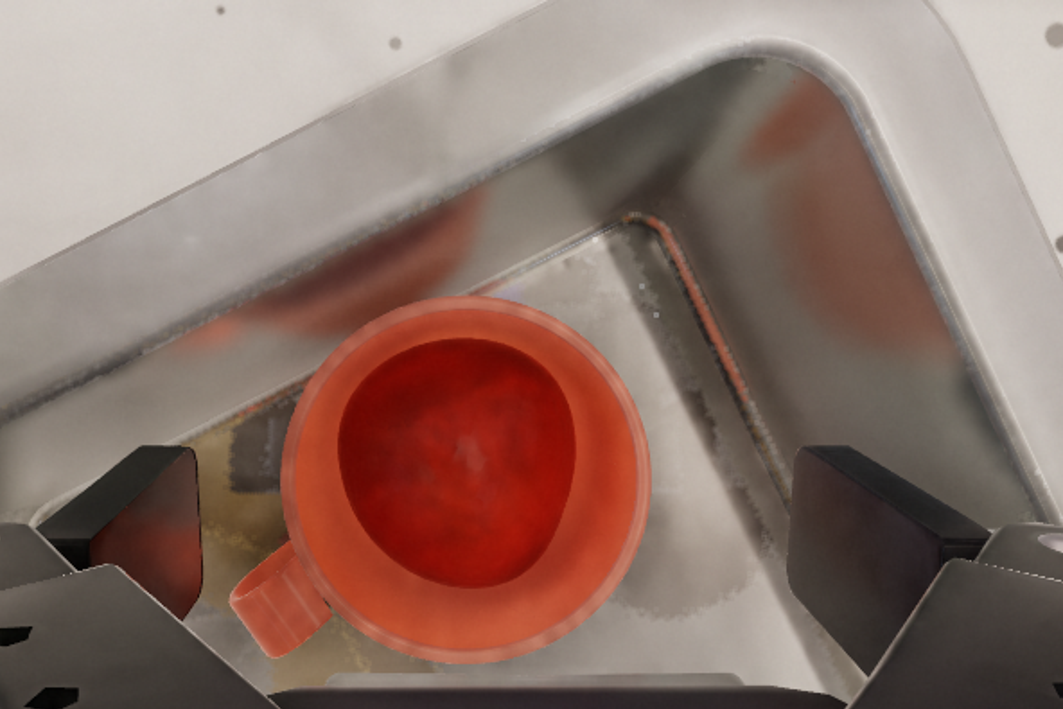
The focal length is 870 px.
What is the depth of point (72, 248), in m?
0.106
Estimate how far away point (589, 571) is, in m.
0.141
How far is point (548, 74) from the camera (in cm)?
10.4
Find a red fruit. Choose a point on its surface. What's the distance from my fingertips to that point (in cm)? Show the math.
Where the fingertips would meet: pixel (491, 474), depth ≈ 13.5 cm
Red fruit: pixel (503, 451), depth ≈ 13.1 cm
Ahead = object depth - fingertip depth = 13.1 - 13.5 = -0.4 cm
Right of the fingertips ≈ 0.2 cm
Down from the fingertips ≈ -0.4 cm
Distance = sqrt(ahead^2 + right^2 + down^2) = sqrt((-0.4)^2 + 0.2^2 + (-0.4)^2) = 0.6 cm
